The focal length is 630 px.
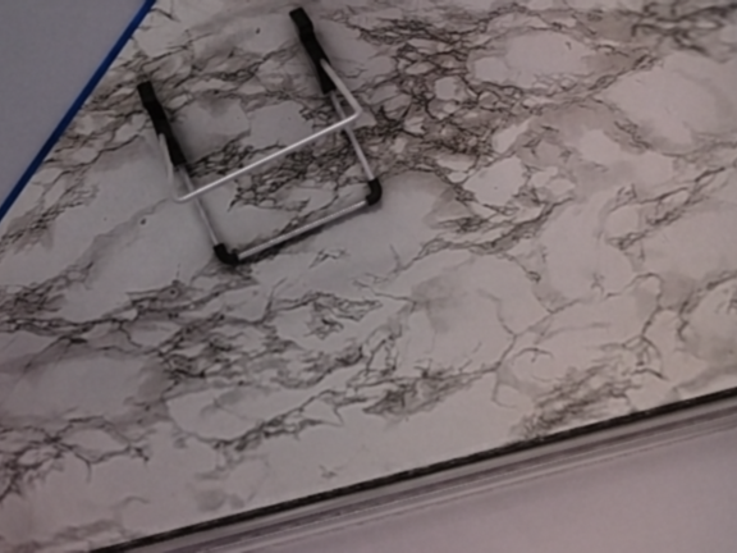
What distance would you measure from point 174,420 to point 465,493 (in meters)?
0.285

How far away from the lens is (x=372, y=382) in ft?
1.915

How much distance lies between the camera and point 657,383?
0.609 meters

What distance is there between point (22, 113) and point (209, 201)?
0.186 m

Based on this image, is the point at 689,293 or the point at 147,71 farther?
the point at 689,293

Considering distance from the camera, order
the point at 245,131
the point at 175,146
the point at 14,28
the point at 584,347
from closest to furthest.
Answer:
the point at 14,28, the point at 175,146, the point at 245,131, the point at 584,347

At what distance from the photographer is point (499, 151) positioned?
23.08 inches

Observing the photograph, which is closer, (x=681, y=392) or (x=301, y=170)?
(x=301, y=170)

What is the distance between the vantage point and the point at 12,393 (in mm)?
554

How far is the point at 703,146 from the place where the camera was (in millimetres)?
605

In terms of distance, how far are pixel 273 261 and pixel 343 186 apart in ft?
0.310

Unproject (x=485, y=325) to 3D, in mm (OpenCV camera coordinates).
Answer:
(109, 46, 591)

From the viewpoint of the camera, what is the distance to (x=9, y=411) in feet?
1.819

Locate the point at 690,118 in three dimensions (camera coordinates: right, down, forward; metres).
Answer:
(0.303, -0.149, 0.602)

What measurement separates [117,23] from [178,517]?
0.423 m

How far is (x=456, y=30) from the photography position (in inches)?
22.76

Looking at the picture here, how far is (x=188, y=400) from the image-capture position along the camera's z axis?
56.9cm
